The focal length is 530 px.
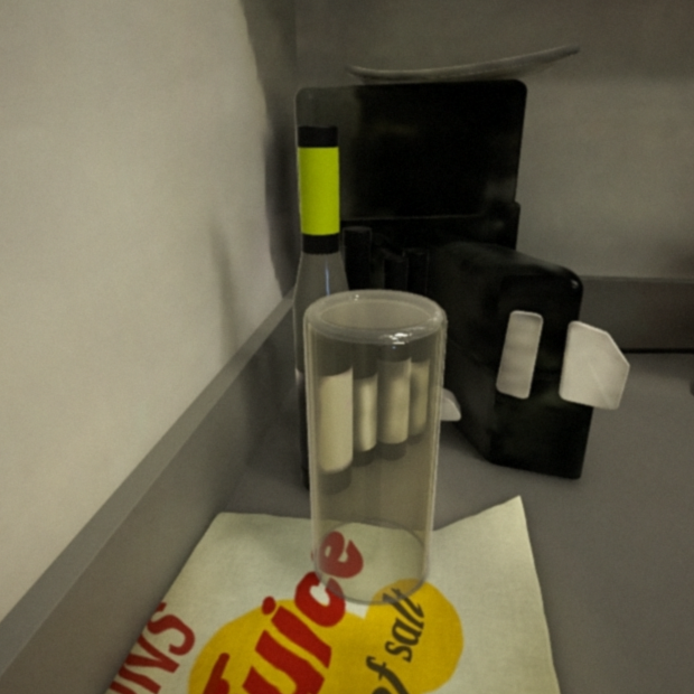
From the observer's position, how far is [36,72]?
0.792 ft

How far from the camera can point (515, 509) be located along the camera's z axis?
42.9cm

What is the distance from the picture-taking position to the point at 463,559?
0.380 metres

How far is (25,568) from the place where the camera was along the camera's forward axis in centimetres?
24.9

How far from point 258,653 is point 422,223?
1.739 ft

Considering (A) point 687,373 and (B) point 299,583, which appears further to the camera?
(A) point 687,373

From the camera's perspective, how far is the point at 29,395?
0.809 feet

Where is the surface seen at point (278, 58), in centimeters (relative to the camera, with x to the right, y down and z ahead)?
(-7.7, -32.3, 60.1)

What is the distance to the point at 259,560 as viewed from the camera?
1.222ft

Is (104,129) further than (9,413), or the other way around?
(104,129)

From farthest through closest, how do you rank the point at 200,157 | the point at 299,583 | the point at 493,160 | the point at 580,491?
the point at 493,160
the point at 580,491
the point at 200,157
the point at 299,583

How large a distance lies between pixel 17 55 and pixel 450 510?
1.336ft

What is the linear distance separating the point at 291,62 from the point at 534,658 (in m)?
0.658

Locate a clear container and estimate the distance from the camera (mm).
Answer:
(387, 431), 290 mm

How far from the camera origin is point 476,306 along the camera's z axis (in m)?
0.491

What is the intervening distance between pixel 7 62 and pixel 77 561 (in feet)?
0.754

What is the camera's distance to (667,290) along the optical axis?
702 millimetres

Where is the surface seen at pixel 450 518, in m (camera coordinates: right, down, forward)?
(0.085, 0.140, 0.435)
